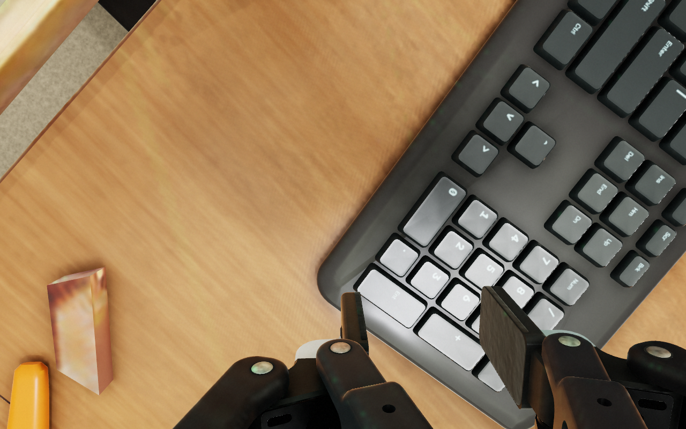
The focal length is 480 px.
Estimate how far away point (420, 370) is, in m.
0.267
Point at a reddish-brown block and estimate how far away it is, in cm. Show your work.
Pixel: (73, 348)
Opposite edges: (75, 273), (83, 386)
Span in the image = √((83 − 75)² + (386 − 273)²) = 113 px
True span ≈ 5.9 cm
Distance = focal length × true span / span in the image = 480 × 5.9 / 113 = 25.1 cm
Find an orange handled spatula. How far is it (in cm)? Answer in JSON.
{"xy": [30, 392], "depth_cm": 25.3}
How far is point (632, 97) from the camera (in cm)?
22.4
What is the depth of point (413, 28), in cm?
23.6
